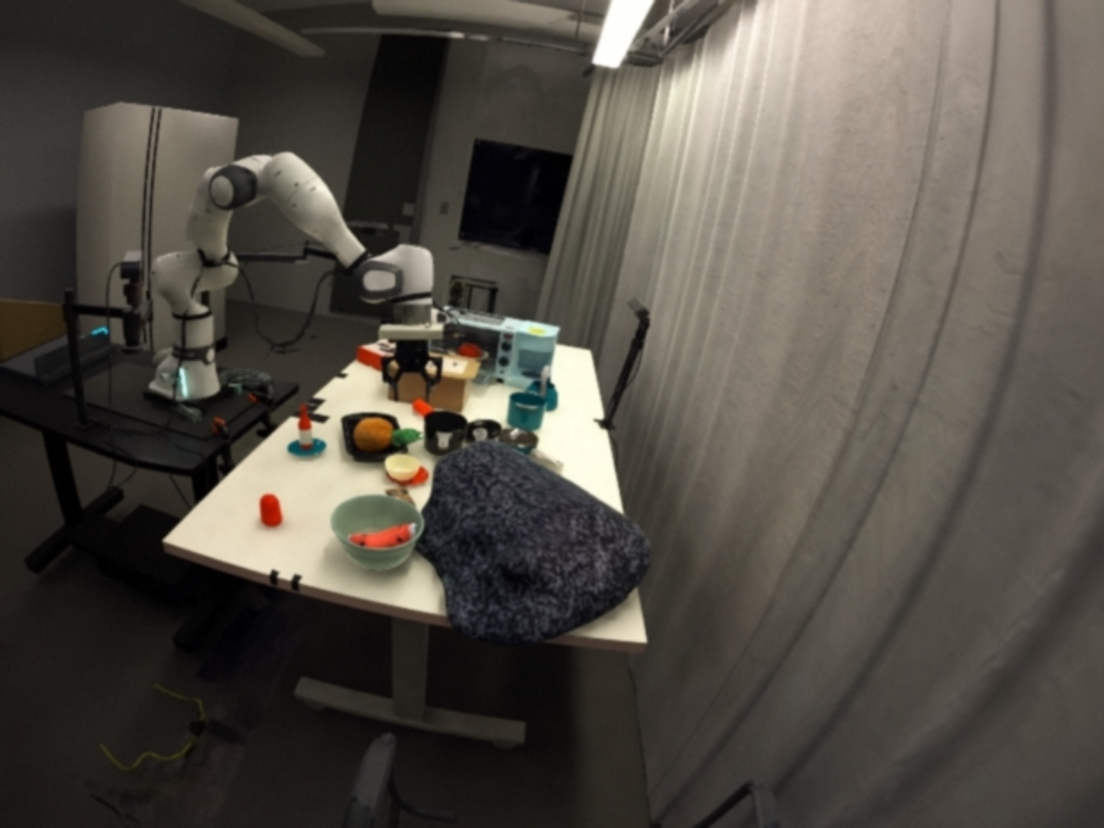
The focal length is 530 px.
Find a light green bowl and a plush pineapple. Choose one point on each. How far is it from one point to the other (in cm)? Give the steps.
Light green bowl: pixel (374, 509), depth ≈ 95.7 cm
Plush pineapple: pixel (377, 431), depth ≈ 124.5 cm
Gap across the image ≈ 16.3 cm
Depth gap = 124.5 - 95.7 = 28.8 cm
Distance = sqrt(gap across the image^2 + depth gap^2) = sqrt(16.3^2 + 28.8^2) = 33.1 cm
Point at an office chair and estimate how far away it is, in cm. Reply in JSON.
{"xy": [383, 768], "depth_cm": 59.3}
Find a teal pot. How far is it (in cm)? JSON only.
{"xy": [534, 407], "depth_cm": 151.1}
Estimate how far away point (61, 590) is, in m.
1.31
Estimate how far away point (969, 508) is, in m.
0.52
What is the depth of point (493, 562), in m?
0.83
